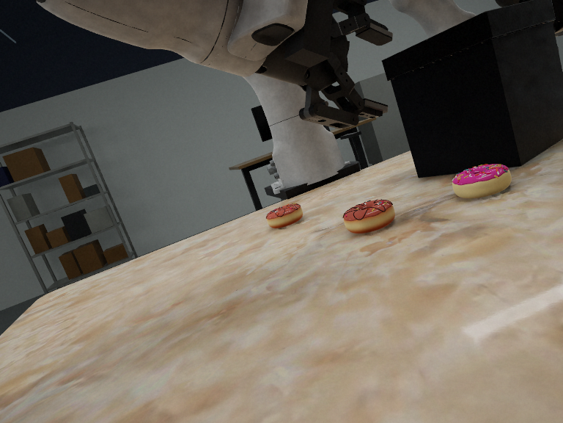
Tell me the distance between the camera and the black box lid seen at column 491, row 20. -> 42.2 centimeters
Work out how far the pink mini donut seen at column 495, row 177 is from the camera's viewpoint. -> 38.5 centimeters
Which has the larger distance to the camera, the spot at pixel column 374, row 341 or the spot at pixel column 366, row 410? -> The spot at pixel column 374, row 341
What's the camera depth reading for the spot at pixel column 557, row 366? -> 16.1 centimeters
